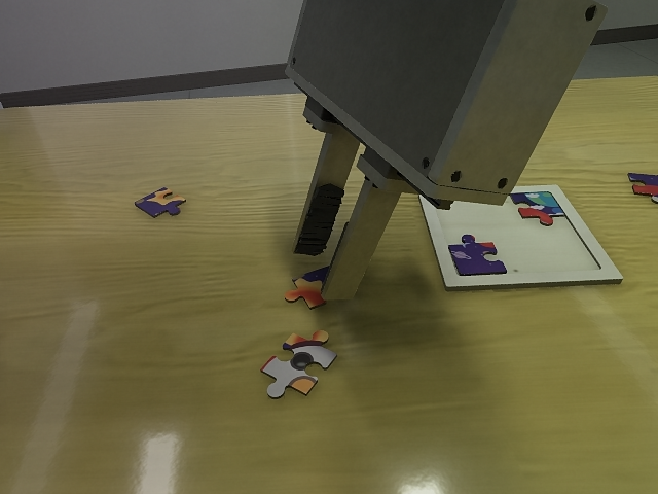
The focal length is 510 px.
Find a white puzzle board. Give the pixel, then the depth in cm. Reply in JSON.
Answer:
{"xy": [565, 263], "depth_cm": 32.8}

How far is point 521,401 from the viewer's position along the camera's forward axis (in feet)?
0.832

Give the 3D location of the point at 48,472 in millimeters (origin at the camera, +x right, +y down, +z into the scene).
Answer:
(-130, 105, 235)

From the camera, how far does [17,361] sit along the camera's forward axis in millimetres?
288

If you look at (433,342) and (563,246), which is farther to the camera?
(563,246)

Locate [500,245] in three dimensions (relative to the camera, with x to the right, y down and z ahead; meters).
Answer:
(0.117, -0.001, 0.346)

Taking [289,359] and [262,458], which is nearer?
[262,458]

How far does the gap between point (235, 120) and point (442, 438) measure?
1.299 feet

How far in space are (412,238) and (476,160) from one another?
0.544 ft

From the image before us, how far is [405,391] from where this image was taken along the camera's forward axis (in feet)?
0.857

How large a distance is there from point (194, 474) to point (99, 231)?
0.224m

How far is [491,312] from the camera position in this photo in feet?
0.990

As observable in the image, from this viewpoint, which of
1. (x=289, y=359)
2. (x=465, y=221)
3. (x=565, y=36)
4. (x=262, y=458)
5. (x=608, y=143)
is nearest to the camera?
(x=565, y=36)

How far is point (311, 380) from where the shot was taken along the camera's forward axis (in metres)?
0.266

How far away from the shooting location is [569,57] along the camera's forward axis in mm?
188

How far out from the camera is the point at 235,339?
29.4 centimetres

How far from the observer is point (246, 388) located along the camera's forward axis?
267mm

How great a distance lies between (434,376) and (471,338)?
0.117ft
